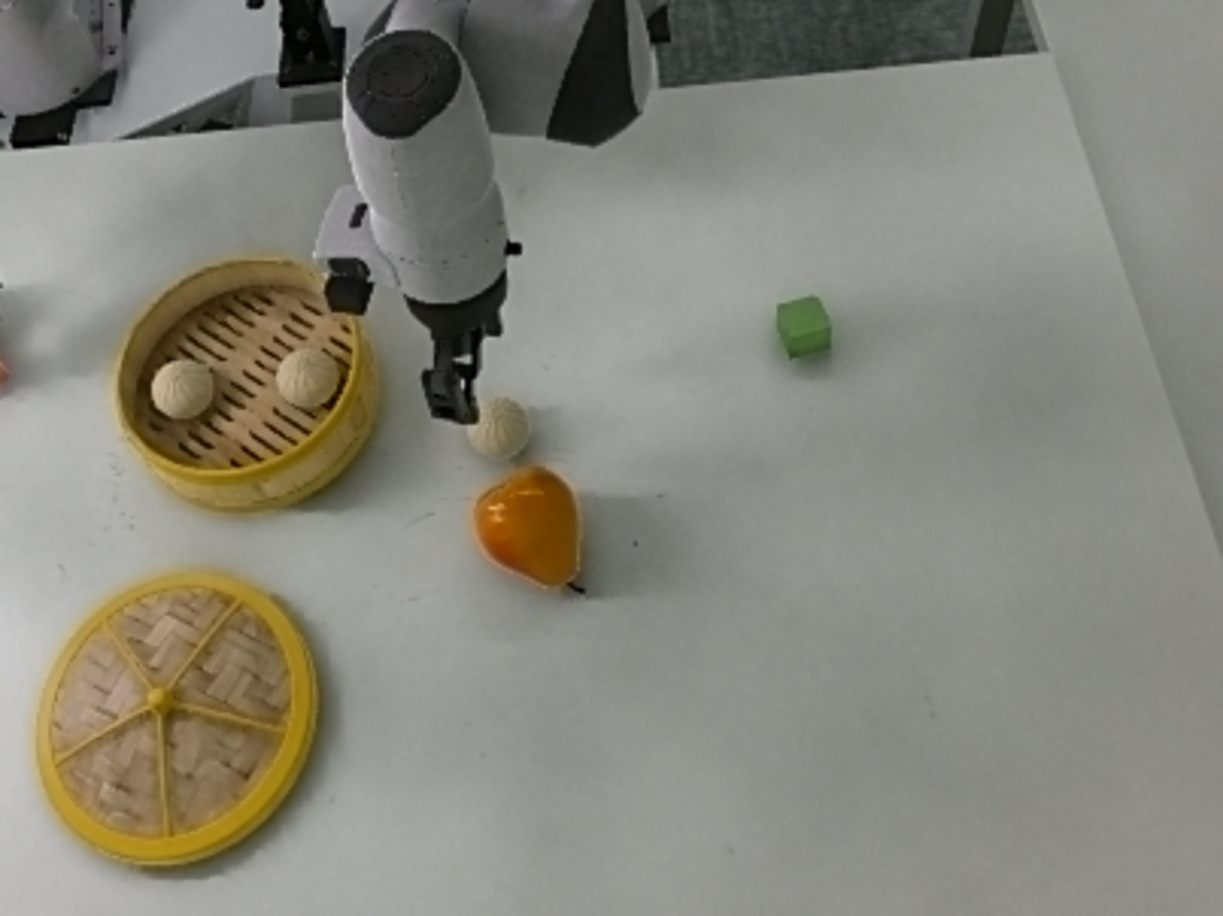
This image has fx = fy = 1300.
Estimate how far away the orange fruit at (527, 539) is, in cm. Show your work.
Actual size ≈ 8.5 cm
Edge pixels: (523, 470), (531, 582)
Size in pixels = √((531 − 523)² + (582 − 470)²) = 112 px
Distance = focal length × actual size / size in pixels = 1300 × 8.5 / 112 = 98.7 cm
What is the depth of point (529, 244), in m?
1.203
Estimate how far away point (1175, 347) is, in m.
1.043
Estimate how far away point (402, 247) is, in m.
0.832
